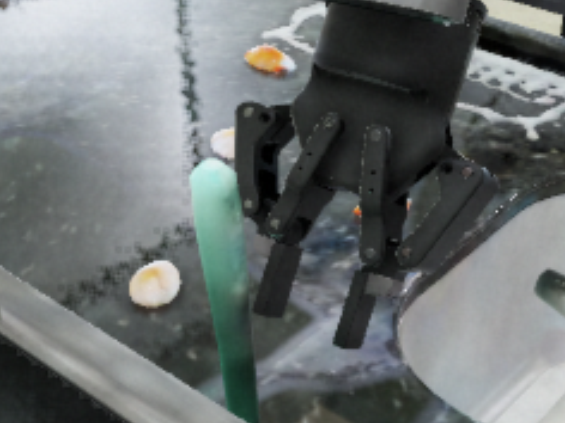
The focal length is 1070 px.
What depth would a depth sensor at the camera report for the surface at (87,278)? Somewhere near 691 mm.
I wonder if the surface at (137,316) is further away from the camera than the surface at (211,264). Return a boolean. true
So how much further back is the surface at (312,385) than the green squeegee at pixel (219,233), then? Just about 185 mm.
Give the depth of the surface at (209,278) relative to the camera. About 429 mm.
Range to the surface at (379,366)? The camera is 607 mm from the surface at (379,366).
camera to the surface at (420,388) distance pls Roughly 591 mm from the viewpoint.
